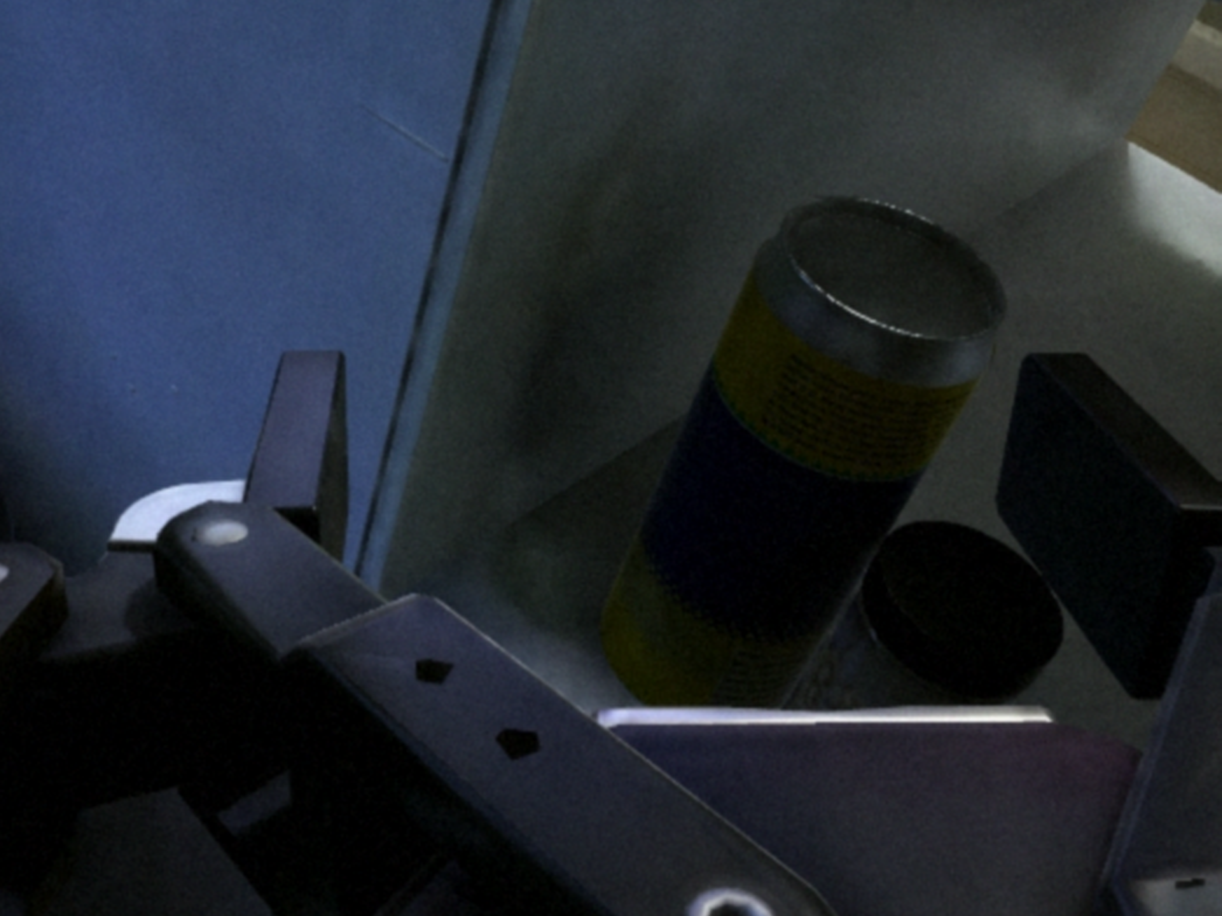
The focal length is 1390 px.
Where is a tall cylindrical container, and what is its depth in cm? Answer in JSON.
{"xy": [821, 302], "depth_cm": 29.4}
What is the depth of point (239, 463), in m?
0.414
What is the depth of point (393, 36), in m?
0.303
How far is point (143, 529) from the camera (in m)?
0.126
